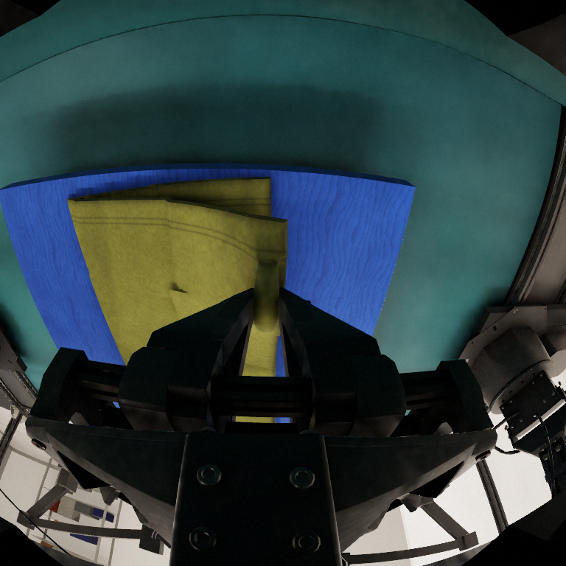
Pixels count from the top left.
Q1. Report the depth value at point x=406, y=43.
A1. 7.0 inches

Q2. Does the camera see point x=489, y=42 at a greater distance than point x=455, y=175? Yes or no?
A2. No

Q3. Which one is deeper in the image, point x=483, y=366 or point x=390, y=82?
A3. Point x=483, y=366

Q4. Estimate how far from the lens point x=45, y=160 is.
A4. 8.6 inches

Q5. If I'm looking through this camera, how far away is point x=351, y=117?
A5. 8.7 inches

